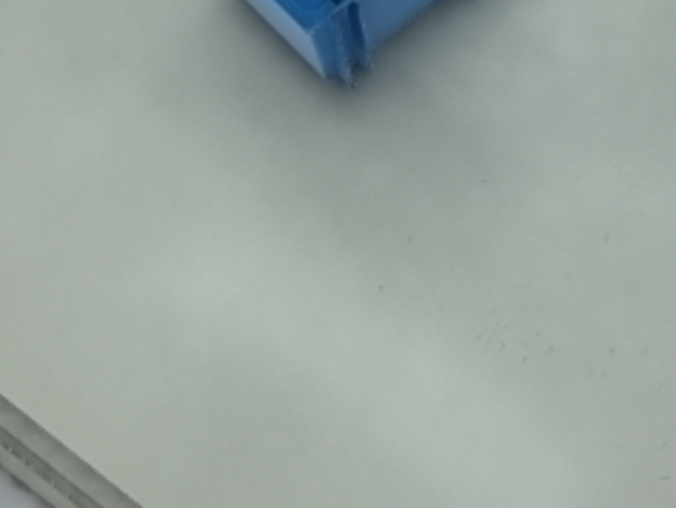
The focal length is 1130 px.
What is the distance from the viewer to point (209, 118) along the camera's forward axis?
932 millimetres

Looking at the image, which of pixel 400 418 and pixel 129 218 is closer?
pixel 400 418

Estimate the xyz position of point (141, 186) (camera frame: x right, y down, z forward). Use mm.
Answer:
(-151, -54, 919)

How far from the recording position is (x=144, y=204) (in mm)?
913

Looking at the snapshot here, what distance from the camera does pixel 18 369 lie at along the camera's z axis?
2.890 feet

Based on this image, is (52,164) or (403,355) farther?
(52,164)

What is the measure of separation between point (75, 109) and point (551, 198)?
15.37 inches

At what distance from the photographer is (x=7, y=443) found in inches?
34.84

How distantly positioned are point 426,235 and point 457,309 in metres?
0.065

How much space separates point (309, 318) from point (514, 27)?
0.296 meters

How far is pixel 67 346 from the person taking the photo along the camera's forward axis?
0.882 m

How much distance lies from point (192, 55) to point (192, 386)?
10.90 inches

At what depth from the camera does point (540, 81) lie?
0.904m

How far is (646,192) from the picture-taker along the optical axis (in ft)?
2.821

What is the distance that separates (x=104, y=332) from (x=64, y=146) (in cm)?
16.0

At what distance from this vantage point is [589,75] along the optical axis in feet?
2.954

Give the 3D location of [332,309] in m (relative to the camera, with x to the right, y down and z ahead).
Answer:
(-0.003, 0.041, 0.863)

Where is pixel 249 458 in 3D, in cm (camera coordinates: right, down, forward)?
(-6.0, 14.4, 83.4)

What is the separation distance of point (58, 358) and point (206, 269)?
122mm

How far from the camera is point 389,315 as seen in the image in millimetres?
855
